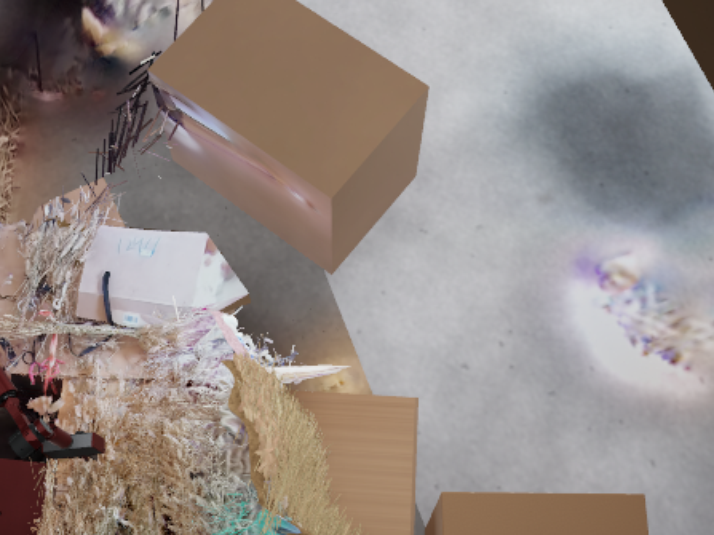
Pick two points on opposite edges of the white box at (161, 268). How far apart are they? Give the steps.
True span: about 26.4 cm
Edge pixels: (158, 312), (164, 230)
Span in pixels = sqrt((164 - 158)^2 + (312 - 230)^2) = 82 px
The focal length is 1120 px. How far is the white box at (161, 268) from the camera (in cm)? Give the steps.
Depth = focal length * true span / span in pixels = 1120 * 26.4 / 82 = 360.6 cm
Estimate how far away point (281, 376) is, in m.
3.207
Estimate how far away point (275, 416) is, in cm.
306.8
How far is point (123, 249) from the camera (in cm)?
342.8
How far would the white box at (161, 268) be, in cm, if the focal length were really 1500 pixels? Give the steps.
Depth = focal length * true span / span in pixels = 1500 * 26.4 / 82 = 482.9 cm
